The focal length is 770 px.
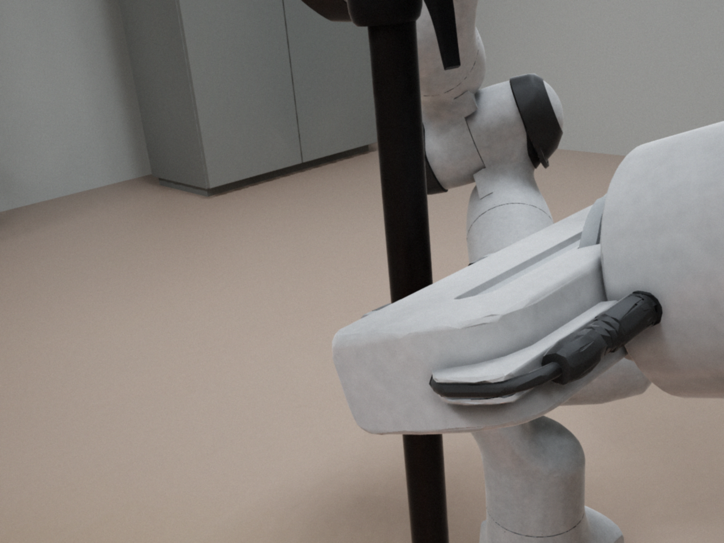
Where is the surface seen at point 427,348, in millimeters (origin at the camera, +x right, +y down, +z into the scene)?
(19, 22, 222)

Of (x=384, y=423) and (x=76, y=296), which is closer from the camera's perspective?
(x=384, y=423)

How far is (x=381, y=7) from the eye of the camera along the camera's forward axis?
0.30m

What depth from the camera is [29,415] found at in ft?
4.87

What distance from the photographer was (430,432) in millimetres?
232

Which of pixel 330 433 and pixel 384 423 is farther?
pixel 330 433

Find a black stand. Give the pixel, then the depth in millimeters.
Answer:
(390, 65), 315 millimeters

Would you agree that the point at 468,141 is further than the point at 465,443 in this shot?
No

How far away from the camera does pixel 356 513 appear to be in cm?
112.1

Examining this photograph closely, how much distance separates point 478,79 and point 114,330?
1225mm

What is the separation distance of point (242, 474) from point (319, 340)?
0.49m

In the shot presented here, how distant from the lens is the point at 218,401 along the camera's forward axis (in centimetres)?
146.8

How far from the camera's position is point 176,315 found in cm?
188.4

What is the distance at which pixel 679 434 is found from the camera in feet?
4.04

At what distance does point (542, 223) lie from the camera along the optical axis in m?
0.91

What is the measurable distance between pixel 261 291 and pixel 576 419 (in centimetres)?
95.0

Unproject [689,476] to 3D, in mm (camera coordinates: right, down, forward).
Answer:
(481, 301, 1130)

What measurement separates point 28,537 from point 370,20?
1088mm
